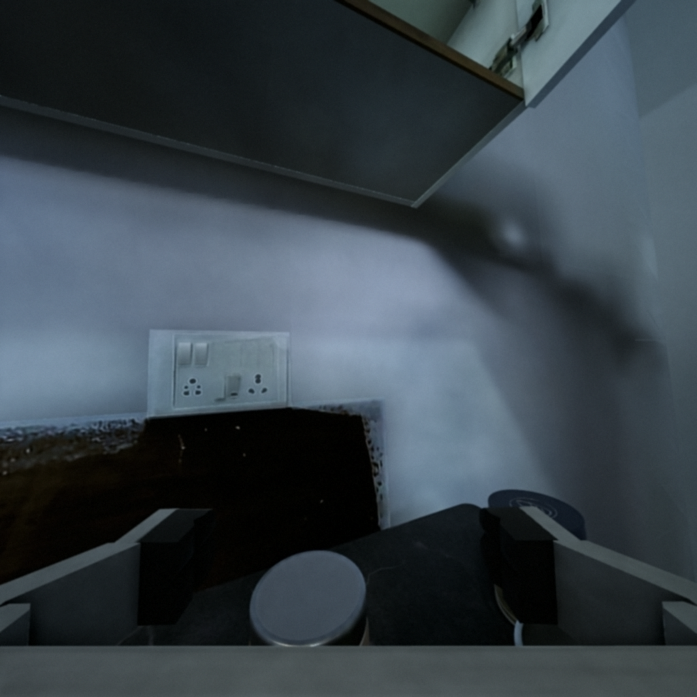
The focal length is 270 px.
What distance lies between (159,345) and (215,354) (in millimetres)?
90

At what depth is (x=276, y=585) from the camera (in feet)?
0.617

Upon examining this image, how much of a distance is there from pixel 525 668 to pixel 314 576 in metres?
0.220

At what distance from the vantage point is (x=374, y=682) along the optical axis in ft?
0.084

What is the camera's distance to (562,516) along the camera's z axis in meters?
0.274

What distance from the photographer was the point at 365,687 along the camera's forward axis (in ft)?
0.082

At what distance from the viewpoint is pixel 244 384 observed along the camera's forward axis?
0.508m

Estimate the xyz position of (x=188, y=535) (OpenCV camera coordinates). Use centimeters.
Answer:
(-3.9, 4.5, 6.4)

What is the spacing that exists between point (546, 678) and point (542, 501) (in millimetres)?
373

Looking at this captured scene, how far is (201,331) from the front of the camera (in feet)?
1.614

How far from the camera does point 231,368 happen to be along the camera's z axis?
1.643 feet

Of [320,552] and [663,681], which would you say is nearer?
[663,681]

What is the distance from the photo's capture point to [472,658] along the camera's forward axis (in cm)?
2.8

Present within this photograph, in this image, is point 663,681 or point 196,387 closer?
point 663,681

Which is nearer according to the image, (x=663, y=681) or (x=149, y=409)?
(x=663, y=681)

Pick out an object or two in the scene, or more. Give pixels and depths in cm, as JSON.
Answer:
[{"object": "white wall switch socket board", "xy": [188, 373], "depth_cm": 47.3}]

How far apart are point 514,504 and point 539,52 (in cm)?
64.1

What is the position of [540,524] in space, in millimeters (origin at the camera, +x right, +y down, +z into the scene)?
(47, 43, 66)
